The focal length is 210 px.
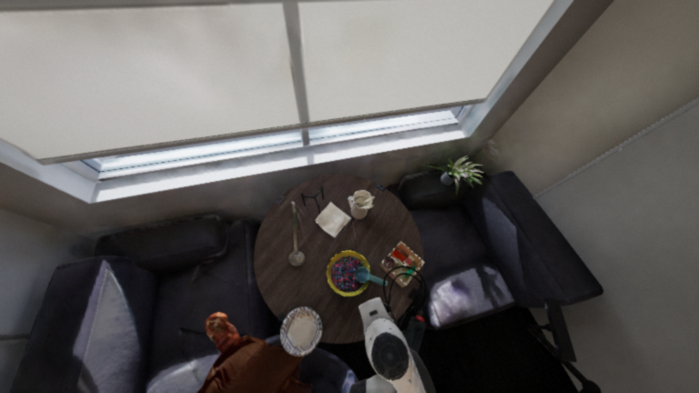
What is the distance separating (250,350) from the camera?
0.94m

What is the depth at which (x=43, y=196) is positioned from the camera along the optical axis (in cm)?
107.4

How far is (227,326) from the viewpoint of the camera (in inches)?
41.49

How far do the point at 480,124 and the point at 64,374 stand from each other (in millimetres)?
2632

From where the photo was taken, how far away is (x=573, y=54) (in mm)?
1181

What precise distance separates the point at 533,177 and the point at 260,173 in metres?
1.88

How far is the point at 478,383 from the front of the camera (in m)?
1.59

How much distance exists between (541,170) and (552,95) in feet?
1.54

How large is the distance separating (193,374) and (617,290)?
2432 millimetres

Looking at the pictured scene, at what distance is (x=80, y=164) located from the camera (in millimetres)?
1155

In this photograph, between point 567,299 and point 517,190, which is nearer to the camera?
point 567,299

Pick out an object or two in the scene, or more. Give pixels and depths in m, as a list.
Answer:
- yellow dish [334, 258]: 0.887 m
- potted plant [456, 175]: 1.572 m
- light teal utensil [359, 272]: 0.873 m
- silver metal scoop [298, 256]: 0.893 m
- white patterned dish [305, 328]: 0.811 m
- light wooden box [416, 262]: 0.960 m

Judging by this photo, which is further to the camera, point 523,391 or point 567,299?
point 523,391

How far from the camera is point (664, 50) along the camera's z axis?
0.90 metres

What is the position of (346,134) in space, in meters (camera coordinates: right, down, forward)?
(-0.023, -0.450, 1.546)

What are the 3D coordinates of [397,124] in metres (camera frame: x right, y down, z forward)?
(0.365, -0.553, 1.638)

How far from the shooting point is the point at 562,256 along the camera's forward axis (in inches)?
52.45

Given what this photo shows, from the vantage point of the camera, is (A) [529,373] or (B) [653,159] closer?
(B) [653,159]
